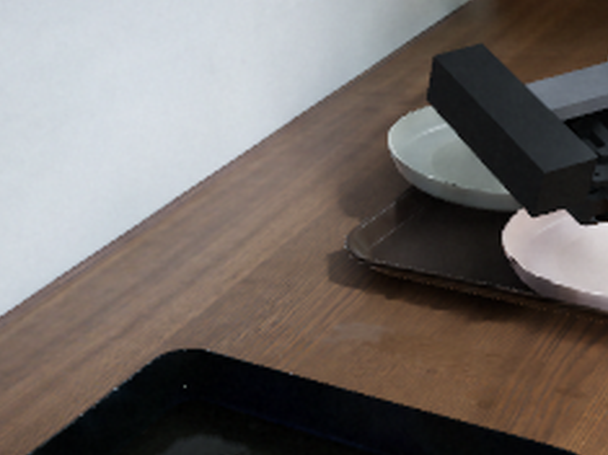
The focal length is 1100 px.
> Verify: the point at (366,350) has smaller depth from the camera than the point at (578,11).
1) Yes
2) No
1) Yes
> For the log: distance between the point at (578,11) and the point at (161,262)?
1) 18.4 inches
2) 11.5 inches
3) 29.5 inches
3) 29.5 inches
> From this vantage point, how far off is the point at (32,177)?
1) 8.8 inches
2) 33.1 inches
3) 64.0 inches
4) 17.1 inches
2) 33.1 inches
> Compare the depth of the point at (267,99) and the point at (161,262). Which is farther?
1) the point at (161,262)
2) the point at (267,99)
2) the point at (267,99)
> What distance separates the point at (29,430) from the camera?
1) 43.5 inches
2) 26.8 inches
2) 26.8 inches
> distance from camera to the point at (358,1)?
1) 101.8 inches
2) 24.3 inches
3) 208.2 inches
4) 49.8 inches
4) 49.8 inches
